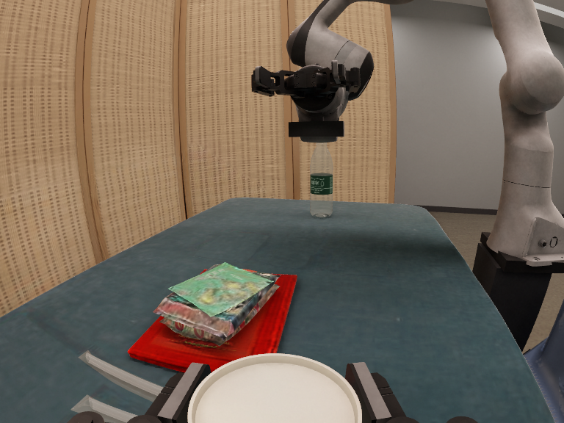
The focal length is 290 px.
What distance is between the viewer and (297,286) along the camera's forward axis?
0.43 m

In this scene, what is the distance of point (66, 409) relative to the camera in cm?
17.1

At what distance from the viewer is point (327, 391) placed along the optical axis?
82 millimetres

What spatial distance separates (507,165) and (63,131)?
3.652ft

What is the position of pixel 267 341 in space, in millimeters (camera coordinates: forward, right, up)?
(288, -15, -139)

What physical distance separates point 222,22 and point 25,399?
1368 millimetres

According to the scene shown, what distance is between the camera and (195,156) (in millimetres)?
1229

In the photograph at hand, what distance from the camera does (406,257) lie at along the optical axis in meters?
0.51

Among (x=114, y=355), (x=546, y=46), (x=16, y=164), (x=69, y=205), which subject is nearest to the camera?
(x=114, y=355)

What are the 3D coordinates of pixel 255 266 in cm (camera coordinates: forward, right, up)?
(50.2, -4.6, -9.6)

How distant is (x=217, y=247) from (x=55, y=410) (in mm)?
450

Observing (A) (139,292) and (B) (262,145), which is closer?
(A) (139,292)

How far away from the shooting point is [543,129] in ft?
1.28

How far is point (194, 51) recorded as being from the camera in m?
1.11

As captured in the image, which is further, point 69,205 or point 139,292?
point 69,205

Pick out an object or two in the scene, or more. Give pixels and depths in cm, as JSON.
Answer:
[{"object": "green sachet", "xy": [225, 279], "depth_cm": 34.6}, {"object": "clear water bottle", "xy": [317, 203], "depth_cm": 78.0}, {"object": "wrapped straw", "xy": [144, 389], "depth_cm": 21.1}]

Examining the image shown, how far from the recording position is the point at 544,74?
28.4 centimetres

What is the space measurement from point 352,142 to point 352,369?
121.7 cm
